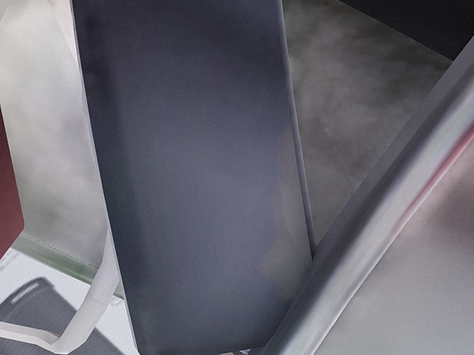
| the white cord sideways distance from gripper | left by 53 mm |
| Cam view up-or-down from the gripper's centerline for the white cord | down |
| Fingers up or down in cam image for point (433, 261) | down |
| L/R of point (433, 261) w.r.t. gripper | right |
